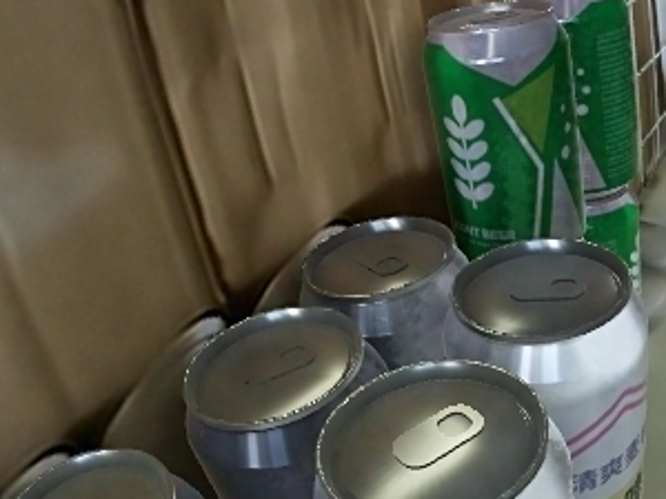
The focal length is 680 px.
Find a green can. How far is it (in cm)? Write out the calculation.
Position in the image: (511, 191)
Opposite edges: (435, 139), (576, 113)
Size in pixels = √((576 - 435)² + (139 - 113)²) = 143 px
Physical size ≈ 6.0 cm
Distance = focal length · physical size / size in pixels = 680 · 6.0 / 143 = 28.5 cm
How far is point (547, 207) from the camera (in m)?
0.28
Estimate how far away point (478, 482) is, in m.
0.14
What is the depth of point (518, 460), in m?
0.14
